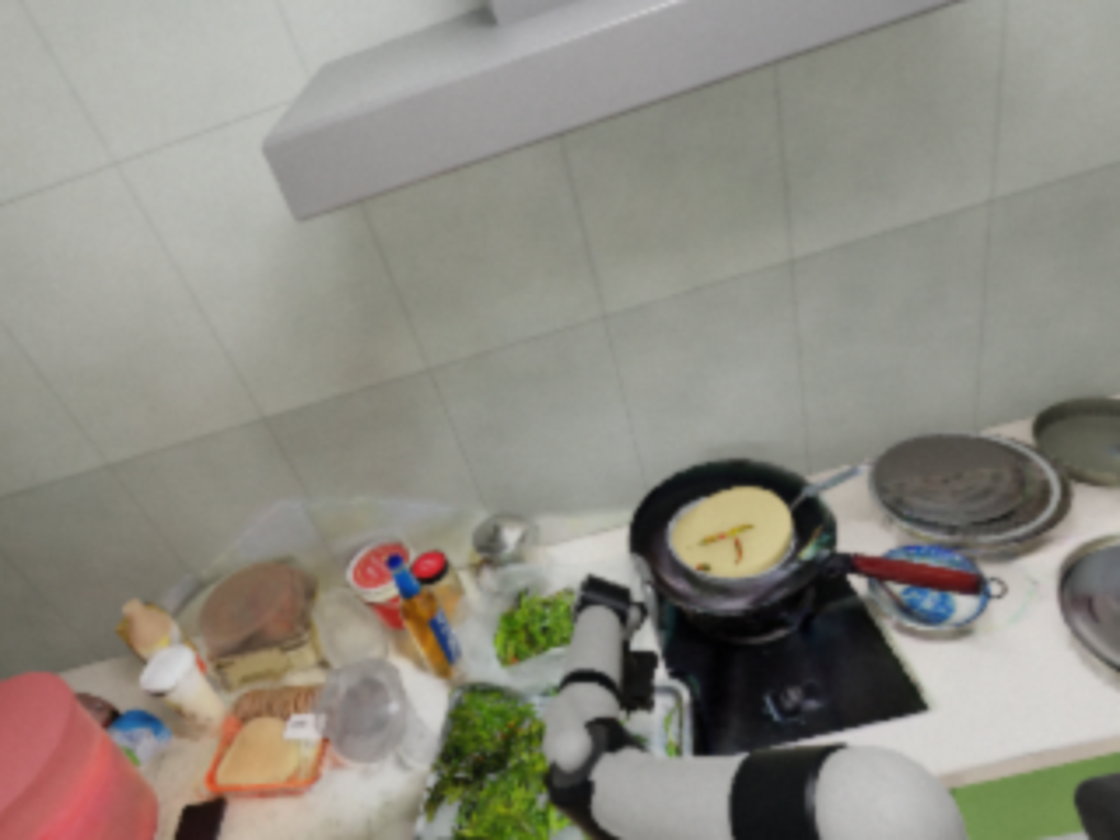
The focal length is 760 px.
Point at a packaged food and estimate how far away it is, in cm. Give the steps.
Pixel: (281, 729)
Endpoints: (262, 689), (269, 787)
Apparent size = √((269 − 262)² + (787 − 689)²) = 98 px
True size ≈ 17.1 cm
Depth = focal length × true size ÷ apparent size = 760 × 17.1 ÷ 98 = 132.6 cm
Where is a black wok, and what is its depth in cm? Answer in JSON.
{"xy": [806, 533], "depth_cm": 121.1}
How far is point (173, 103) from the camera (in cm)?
101.4
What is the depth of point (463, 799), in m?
1.108
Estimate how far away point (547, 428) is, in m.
1.342
